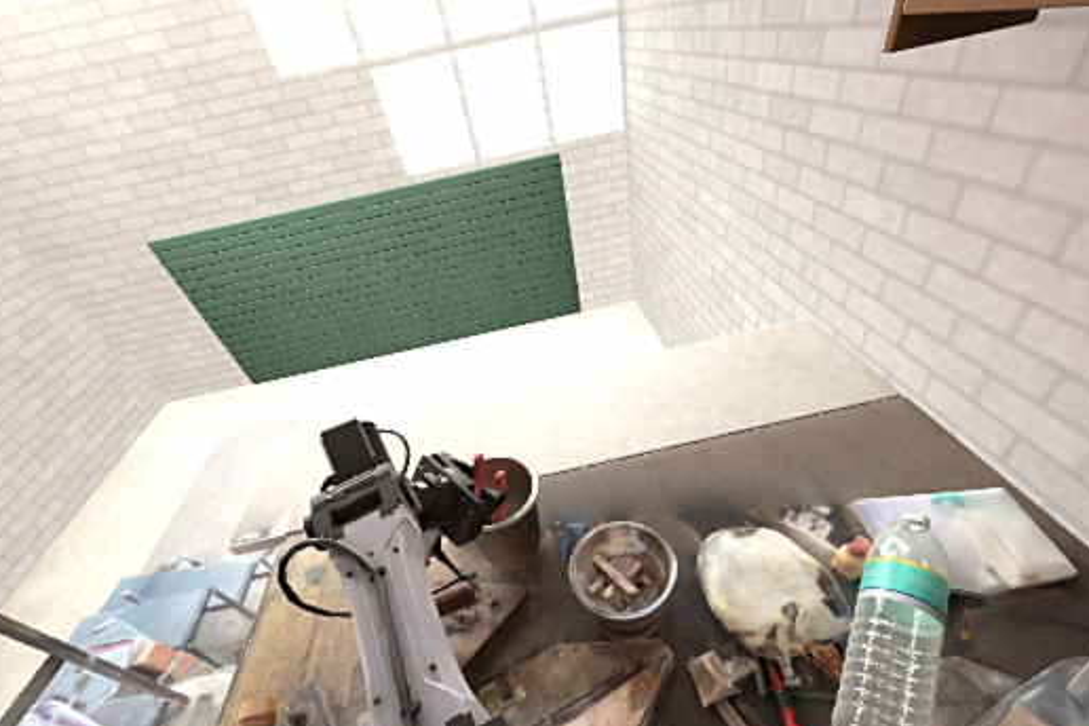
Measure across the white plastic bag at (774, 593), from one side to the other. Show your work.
Real span ≈ 14.0 cm
Opposite edges: (739, 641), (806, 552)
Span in pixels = √((806 - 739)² + (641 - 552)²) = 111 px
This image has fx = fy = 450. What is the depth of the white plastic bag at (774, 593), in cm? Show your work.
Distance from the camera = focal length × real span / span in pixels = 450 × 14.0 / 111 = 56.8 cm
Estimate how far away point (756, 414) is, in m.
0.892
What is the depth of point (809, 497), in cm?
73.5
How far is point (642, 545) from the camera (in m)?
0.639
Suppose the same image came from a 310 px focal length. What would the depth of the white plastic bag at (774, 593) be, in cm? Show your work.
Distance from the camera = focal length × real span / span in pixels = 310 × 14.0 / 111 = 39.1 cm
